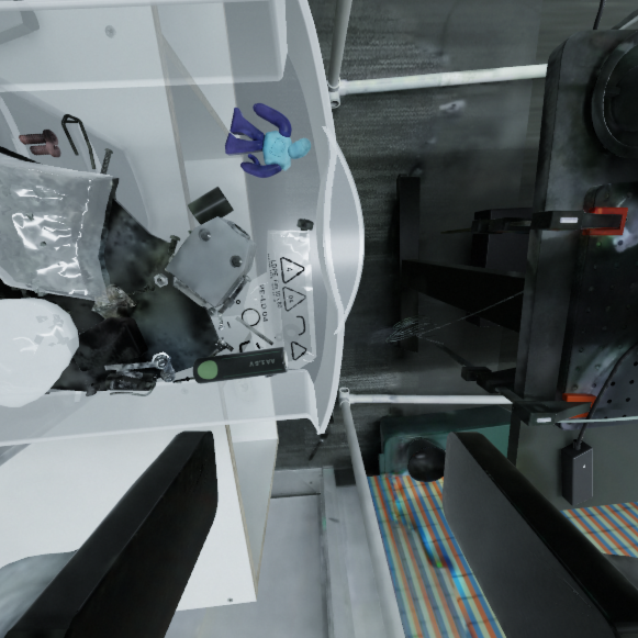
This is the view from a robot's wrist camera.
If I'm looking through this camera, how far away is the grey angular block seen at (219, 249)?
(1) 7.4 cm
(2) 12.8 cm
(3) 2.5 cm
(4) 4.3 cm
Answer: (2) 12.8 cm
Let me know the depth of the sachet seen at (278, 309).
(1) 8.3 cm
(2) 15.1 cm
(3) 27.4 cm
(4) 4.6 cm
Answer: (2) 15.1 cm
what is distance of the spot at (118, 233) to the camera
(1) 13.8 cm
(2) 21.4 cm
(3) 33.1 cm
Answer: (1) 13.8 cm
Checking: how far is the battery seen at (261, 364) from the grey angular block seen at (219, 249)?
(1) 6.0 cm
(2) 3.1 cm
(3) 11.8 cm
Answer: (1) 6.0 cm
